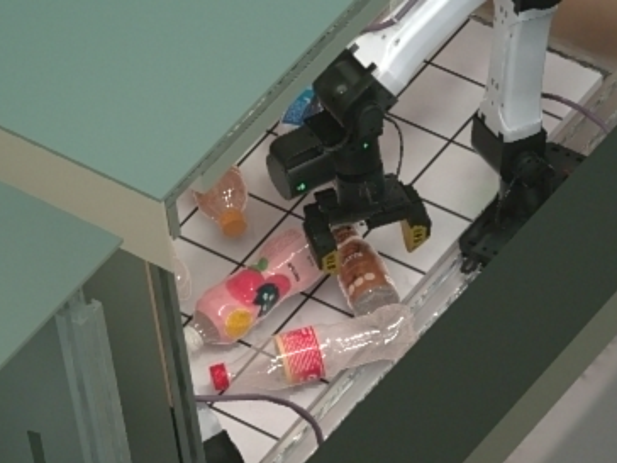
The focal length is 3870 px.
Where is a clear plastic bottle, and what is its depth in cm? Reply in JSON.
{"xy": [282, 358], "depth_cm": 442.7}
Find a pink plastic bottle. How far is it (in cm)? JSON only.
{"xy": [216, 316], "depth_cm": 447.4}
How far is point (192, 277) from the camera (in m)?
4.596
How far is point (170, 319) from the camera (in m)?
3.438
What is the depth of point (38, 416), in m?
3.514
